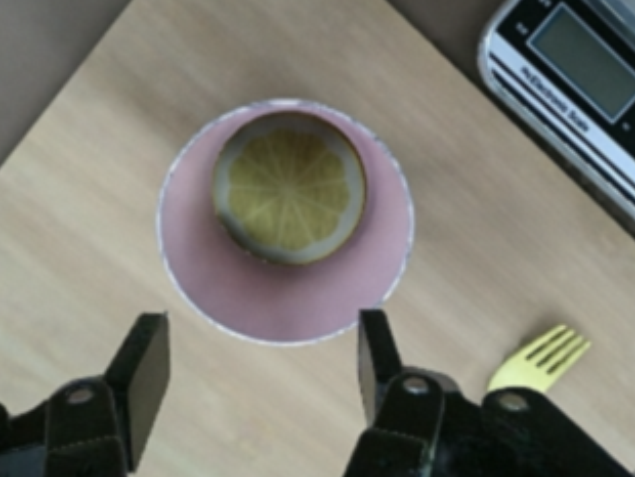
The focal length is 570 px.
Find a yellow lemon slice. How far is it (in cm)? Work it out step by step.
Location: (287, 177)
Edge pixels: (254, 118), (324, 257)
Size in the image = sqrt((324 - 254)^2 + (257 - 118)^2) = 156 px
Actual size ≈ 5.7 cm
Distance from the camera = focal length * actual size / size in the image = 570 * 5.7 / 156 = 20.8 cm
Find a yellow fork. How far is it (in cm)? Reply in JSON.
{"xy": [515, 377], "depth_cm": 27.7}
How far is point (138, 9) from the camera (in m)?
0.23
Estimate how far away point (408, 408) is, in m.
0.11
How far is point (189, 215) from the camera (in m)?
0.19
